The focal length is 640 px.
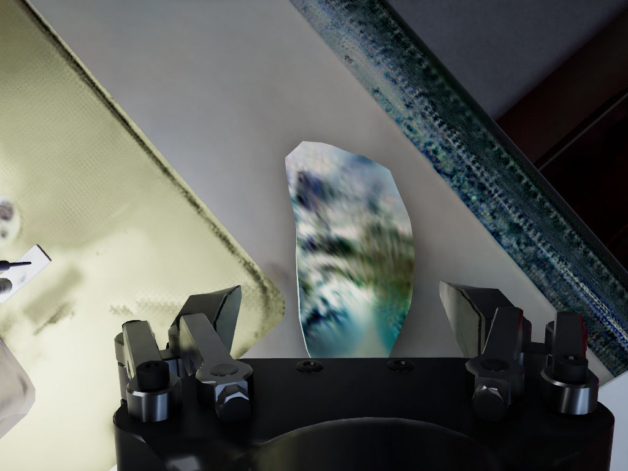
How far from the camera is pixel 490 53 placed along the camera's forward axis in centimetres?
73.3

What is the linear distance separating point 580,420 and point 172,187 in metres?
0.205

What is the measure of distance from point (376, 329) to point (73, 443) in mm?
145

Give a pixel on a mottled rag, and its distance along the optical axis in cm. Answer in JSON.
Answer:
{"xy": [357, 321], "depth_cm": 25.5}

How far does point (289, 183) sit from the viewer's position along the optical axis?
9.99 inches

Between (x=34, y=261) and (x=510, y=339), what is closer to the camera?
(x=510, y=339)

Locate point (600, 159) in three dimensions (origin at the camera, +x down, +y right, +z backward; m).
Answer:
(-0.118, 0.443, -0.991)

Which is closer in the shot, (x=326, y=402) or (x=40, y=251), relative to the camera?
(x=326, y=402)

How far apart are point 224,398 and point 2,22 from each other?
23.9cm

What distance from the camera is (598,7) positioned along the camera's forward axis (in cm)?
73.0

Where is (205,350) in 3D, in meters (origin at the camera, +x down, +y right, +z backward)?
(0.024, -0.023, -0.133)

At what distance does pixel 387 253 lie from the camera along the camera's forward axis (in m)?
0.239

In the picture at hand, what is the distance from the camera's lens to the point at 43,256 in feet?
0.889

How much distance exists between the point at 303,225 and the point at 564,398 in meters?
0.153

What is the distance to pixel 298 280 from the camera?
264 mm

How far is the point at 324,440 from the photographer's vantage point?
0.289 ft

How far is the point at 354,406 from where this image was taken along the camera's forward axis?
121 mm
